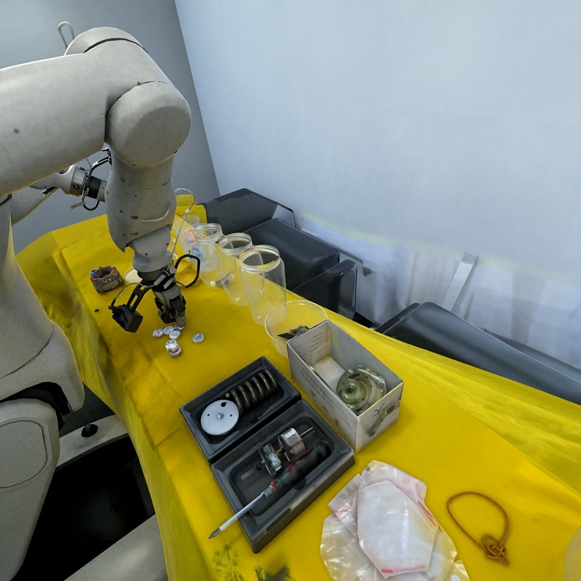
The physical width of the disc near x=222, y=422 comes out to 3 inches.
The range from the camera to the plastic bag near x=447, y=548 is 17 inches.
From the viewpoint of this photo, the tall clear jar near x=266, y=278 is 27 inches away.
